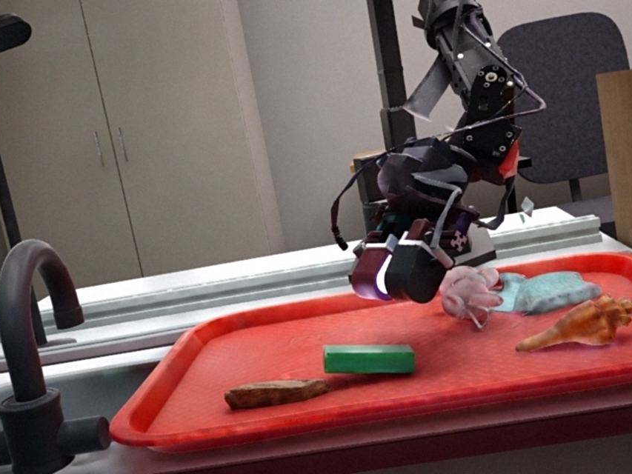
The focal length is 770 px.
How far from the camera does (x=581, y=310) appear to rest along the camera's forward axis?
0.51m

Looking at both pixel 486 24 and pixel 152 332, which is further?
pixel 152 332

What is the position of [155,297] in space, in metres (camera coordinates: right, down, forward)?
(-0.204, 0.077, 0.984)

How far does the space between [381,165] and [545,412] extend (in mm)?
200

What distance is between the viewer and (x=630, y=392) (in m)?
0.45

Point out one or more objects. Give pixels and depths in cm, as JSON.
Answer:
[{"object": "teal cloth", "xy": [533, 298], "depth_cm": 61.5}, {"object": "pink plush bunny", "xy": [465, 281], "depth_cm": 63.0}, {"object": "shell", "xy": [581, 321], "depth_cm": 51.2}, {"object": "green block", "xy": [333, 359], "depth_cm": 52.5}]

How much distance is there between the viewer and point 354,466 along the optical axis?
456 millimetres

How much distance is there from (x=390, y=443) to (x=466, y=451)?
0.04 meters

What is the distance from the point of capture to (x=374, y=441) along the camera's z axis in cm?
45.0

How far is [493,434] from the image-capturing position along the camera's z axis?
44.6 centimetres

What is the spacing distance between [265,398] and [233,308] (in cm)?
44.1

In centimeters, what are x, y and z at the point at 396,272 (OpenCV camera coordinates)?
(5.3, 2.4, 51.2)

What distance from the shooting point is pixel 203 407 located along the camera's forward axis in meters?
0.55

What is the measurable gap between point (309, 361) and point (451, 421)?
6.63 inches

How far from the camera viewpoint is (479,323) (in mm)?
619

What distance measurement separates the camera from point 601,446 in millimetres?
453

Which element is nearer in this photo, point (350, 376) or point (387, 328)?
point (350, 376)

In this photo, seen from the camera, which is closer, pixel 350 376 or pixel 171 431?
pixel 171 431
